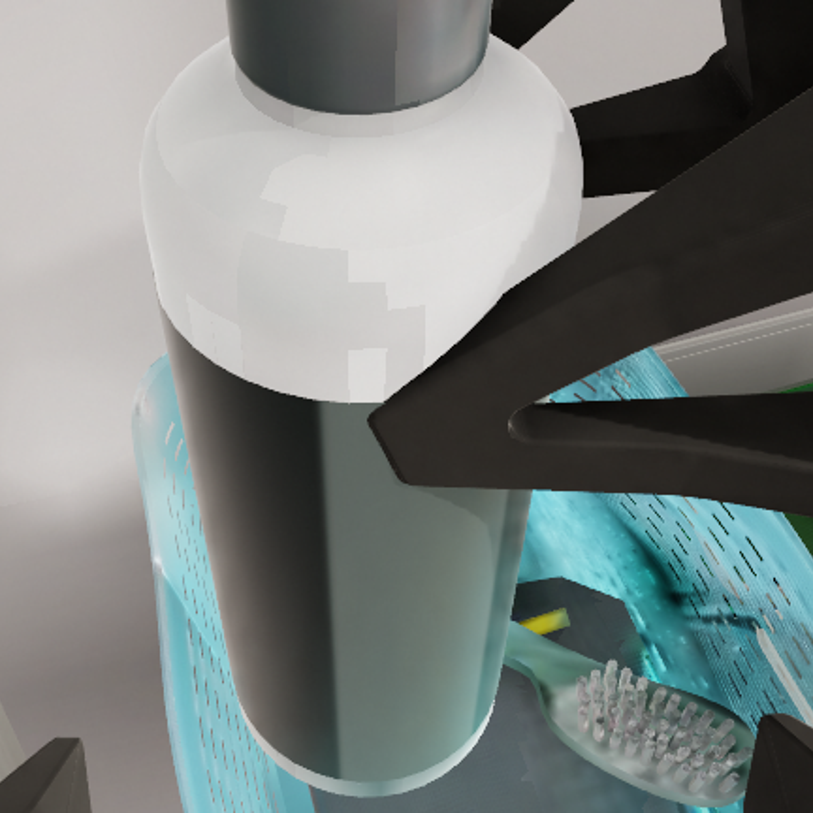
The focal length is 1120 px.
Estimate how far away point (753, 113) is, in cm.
16.1
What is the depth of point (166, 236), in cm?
11.8
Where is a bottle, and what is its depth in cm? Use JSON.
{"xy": [403, 640], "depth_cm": 16.0}
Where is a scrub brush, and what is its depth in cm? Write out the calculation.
Pixel: (663, 755)
Endpoints: (602, 769), (640, 677)
Apparent span = sqrt((640 - 602)^2 + (769 - 677)^2) = 100 px
Actual span ≈ 3.2 cm
Distance = focal length * actual span / apparent span = 1120 * 3.2 / 100 = 35.8 cm
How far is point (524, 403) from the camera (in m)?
0.12
